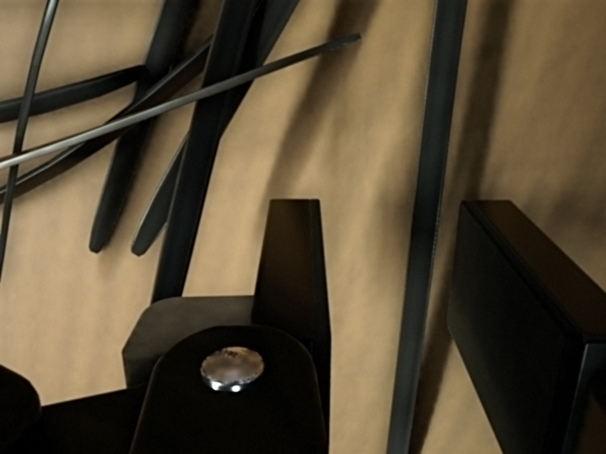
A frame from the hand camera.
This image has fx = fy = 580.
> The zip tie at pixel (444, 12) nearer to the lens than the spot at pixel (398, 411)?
yep
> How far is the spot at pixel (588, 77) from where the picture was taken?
It's roughly 3.7 inches from the lens.
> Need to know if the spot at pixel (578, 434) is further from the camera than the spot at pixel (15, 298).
nope
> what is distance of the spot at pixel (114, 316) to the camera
Close to 4.5 inches.
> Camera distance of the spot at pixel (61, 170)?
It's 3.8 inches away.
